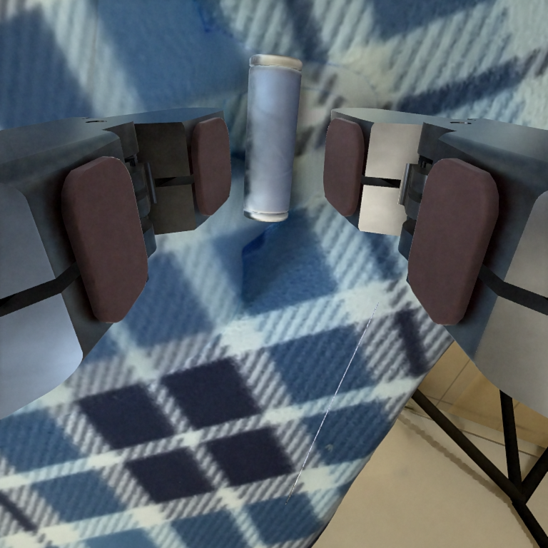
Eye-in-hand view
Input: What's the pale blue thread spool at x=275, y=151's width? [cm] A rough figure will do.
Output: About 2 cm
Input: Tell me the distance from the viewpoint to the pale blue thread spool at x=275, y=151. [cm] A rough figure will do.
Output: About 14 cm
